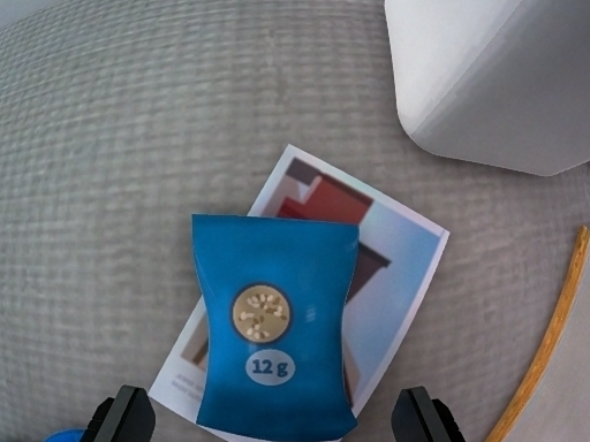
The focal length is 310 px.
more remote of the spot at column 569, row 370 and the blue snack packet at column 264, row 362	the spot at column 569, row 370
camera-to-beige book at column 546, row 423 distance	4.9 inches
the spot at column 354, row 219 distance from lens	5.6 inches
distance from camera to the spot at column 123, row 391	3.0 inches
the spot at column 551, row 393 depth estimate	5.0 inches
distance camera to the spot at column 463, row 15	2.9 inches
